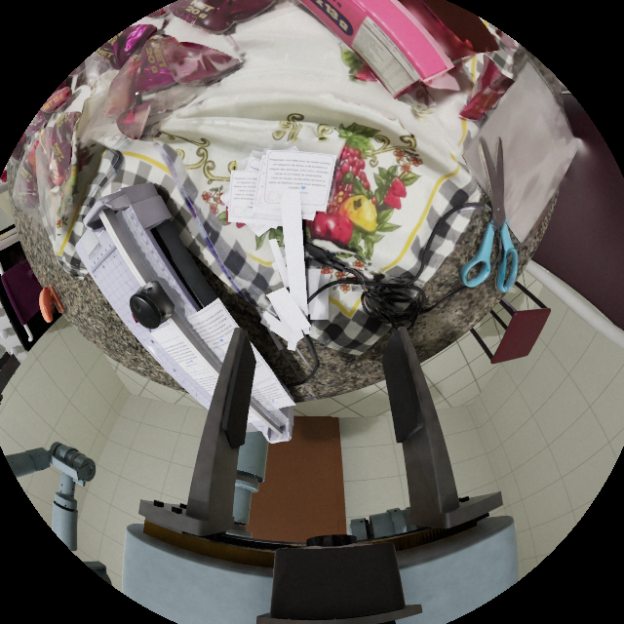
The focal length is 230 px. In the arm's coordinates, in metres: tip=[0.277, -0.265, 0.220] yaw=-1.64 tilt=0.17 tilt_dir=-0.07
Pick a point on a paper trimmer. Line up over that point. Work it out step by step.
Paper trimmer: at (137, 258)
Spot straight below the gripper: (316, 256)
Offset right in the image ~ -0.165 m
Offset up in the image ~ 0.030 m
Image right, in the arm's axes = (cos(yaw), sin(yaw)) = (cos(-1.64), sin(-1.64)) = (-0.069, -0.998)
Image up, in the arm's axes = (-sin(yaw), cos(yaw)) = (0.998, -0.069)
Move = offset right * image right + offset up * image up = -0.165 * (-0.069, -0.998) + 0.030 * (0.998, -0.069) = (0.041, 0.163) m
New position = tip + move = (0.277, -0.265) + (0.041, 0.163) = (0.318, -0.102) m
Distance to move = sqrt(0.041**2 + 0.163**2) = 0.168 m
Already lined up (within 0.02 m)? 0.168 >= 0.02, so no
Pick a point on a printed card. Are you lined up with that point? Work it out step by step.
Printed card: at (312, 188)
Spot straight below the gripper: (316, 256)
Offset right in the image ~ -0.004 m
Offset up in the image ~ 0.069 m
Image right, in the arm's axes = (cos(yaw), sin(yaw)) = (cos(-1.64), sin(-1.64)) = (-0.069, -0.998)
Image up, in the arm's axes = (-sin(yaw), cos(yaw)) = (0.998, -0.069)
Move = offset right * image right + offset up * image up = -0.004 * (-0.069, -0.998) + 0.069 * (0.998, -0.069) = (0.069, -0.001) m
New position = tip + move = (0.277, -0.265) + (0.069, -0.001) = (0.346, -0.266) m
Distance to move = sqrt(0.069**2 + (-0.001)**2) = 0.069 m
Lined up (within 0.02 m)? 0.069 >= 0.02, so no
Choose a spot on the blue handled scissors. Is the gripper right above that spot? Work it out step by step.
Blue handled scissors: at (486, 248)
Spot straight below the gripper: (316, 256)
Offset right in the image ~ 0.208 m
Offset up in the image ~ 0.024 m
Image right, in the arm's axes = (cos(yaw), sin(yaw)) = (cos(-1.64), sin(-1.64)) = (-0.069, -0.998)
Image up, in the arm's axes = (-sin(yaw), cos(yaw)) = (0.998, -0.069)
Move = offset right * image right + offset up * image up = 0.208 * (-0.069, -0.998) + 0.024 * (0.998, -0.069) = (0.010, -0.209) m
New position = tip + move = (0.277, -0.265) + (0.010, -0.209) = (0.287, -0.474) m
Distance to move = sqrt(0.010**2 + (-0.209)**2) = 0.209 m
Lined up (within 0.02 m)? 0.209 >= 0.02, so no
